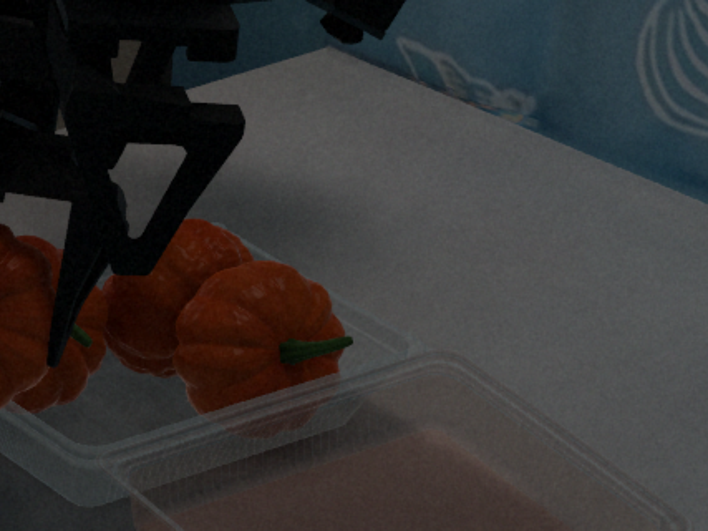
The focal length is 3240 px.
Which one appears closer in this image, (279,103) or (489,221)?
(489,221)

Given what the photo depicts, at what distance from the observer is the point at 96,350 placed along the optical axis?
64.20 inches

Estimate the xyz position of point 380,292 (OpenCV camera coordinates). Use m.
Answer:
(0.015, 0.015, 1.812)

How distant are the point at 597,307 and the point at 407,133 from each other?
25.4 centimetres

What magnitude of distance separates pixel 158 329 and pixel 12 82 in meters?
0.226

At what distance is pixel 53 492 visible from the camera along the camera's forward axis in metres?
1.576

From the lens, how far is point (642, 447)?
1672 millimetres

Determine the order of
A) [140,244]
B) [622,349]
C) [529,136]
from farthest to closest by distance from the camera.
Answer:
[529,136]
[622,349]
[140,244]

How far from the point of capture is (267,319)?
1.601 m

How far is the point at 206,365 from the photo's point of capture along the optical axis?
1.595 meters

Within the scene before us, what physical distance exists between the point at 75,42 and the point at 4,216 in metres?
0.668

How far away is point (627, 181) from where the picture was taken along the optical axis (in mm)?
1987

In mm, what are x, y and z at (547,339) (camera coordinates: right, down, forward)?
(106, 40, 1777)

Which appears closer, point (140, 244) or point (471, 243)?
point (140, 244)

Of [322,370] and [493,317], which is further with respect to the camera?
[493,317]

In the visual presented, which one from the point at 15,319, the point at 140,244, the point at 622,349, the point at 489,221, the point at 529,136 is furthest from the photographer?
the point at 529,136

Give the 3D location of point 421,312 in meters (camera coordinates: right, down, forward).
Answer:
(0.038, 0.026, 1.794)

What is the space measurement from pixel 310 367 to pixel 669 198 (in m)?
0.420

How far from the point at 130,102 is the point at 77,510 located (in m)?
0.413

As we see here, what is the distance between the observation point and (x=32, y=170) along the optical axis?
57.22 inches

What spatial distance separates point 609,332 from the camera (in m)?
1.792

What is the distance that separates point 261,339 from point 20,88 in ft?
0.677

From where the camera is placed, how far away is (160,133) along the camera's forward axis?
47.58 inches
